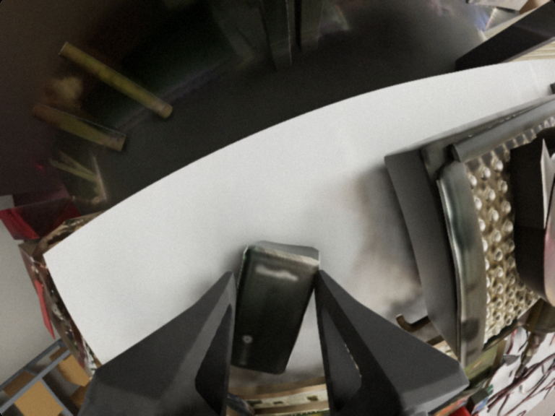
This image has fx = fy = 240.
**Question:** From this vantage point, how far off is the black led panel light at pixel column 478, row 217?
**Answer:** 6.0 cm.

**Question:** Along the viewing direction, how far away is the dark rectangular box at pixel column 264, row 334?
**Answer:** 10.8 cm.

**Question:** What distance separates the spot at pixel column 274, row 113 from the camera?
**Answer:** 50.5 cm.

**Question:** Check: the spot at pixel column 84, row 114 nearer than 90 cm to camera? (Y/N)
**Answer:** Y.

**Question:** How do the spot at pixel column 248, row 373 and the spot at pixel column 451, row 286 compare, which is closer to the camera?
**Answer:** The spot at pixel column 451, row 286.

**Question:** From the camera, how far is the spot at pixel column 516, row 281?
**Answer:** 6.0 cm.

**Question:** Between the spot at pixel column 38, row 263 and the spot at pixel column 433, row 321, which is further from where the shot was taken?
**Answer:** The spot at pixel column 38, row 263.

